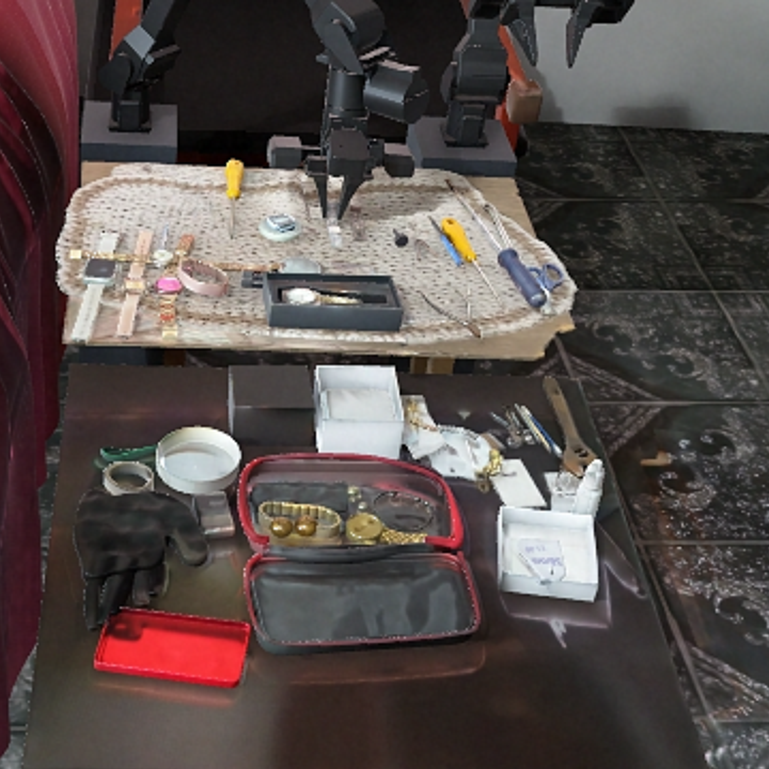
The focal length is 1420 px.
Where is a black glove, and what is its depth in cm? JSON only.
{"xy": [114, 543], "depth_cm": 146.1}
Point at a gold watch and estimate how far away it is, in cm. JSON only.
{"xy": [353, 528], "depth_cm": 149.2}
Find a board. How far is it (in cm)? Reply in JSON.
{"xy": [532, 342], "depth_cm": 170.0}
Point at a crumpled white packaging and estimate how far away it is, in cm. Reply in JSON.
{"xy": [464, 445], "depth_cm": 162.0}
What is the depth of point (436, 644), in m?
1.386
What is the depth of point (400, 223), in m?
1.909
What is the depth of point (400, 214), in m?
1.928
